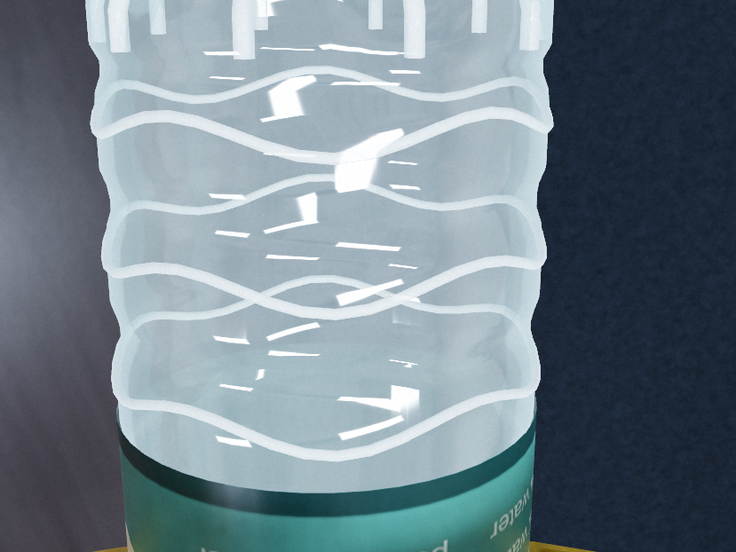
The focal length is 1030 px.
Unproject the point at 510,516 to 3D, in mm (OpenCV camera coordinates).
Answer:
(19, 33, 139)

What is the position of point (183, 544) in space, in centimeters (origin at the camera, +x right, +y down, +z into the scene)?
(-2.4, 3.4, 13.1)

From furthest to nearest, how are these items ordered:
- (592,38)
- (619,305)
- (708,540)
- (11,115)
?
(11,115)
(708,540)
(619,305)
(592,38)

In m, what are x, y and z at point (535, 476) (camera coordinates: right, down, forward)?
(0.058, 0.069, 0.354)

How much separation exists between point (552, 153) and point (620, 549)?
147 mm

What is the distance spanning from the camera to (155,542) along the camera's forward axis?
136 millimetres

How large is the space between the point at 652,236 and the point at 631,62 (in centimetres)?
5.6

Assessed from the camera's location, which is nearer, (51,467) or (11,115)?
(11,115)

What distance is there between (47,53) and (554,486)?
22.28 inches

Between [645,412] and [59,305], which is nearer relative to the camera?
[645,412]

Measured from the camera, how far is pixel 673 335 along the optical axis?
0.338 metres

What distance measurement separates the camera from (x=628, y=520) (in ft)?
1.182

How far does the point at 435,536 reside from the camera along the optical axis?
0.129 meters

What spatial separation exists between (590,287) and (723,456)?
80 mm

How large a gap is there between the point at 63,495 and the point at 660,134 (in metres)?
0.715

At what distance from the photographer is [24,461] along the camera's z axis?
2.888ft

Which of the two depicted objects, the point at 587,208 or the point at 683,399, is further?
the point at 683,399

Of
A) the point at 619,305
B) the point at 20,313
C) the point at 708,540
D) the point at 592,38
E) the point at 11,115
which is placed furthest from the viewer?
the point at 20,313

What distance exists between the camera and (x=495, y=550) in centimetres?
13.7

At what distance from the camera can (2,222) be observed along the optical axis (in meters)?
0.811

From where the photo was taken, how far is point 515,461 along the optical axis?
13.7cm

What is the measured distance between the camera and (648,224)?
1.067 ft

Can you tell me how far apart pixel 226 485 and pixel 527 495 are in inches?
1.76
